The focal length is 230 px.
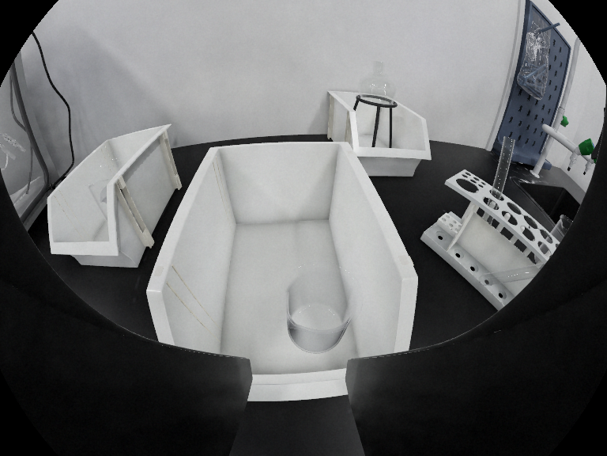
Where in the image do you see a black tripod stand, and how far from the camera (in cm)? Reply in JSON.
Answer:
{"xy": [375, 129], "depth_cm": 36.2}

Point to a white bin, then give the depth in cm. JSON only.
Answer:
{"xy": [144, 175], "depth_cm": 25.8}

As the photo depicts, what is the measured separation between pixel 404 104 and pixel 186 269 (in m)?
0.596

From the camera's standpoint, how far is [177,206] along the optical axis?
1.079ft

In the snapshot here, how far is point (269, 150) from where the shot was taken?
23.3 cm

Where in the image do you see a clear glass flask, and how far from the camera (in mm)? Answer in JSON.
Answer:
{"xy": [372, 86], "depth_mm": 324}

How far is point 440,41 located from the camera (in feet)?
1.194

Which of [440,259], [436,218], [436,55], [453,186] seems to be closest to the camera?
[453,186]

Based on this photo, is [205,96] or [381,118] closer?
[205,96]

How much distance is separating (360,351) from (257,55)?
529 mm

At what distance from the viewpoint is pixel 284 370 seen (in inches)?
6.72

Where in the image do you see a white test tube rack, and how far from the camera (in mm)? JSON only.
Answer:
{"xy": [473, 248], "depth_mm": 248}

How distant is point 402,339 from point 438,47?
63.6cm

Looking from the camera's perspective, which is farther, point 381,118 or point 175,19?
point 381,118

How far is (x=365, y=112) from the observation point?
49.4 cm

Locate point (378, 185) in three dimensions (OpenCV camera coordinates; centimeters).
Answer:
(13.0, -7.3, 37.7)

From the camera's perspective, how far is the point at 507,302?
0.652ft

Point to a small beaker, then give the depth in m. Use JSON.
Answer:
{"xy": [323, 307], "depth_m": 0.213}

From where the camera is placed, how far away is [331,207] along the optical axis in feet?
0.942

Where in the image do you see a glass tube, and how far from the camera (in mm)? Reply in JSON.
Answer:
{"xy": [483, 279], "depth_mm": 210}

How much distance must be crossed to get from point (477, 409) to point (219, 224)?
0.234 metres

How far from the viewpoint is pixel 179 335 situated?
0.377ft

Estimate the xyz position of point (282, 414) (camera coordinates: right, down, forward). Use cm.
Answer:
(-1.7, 15.2, 14.5)
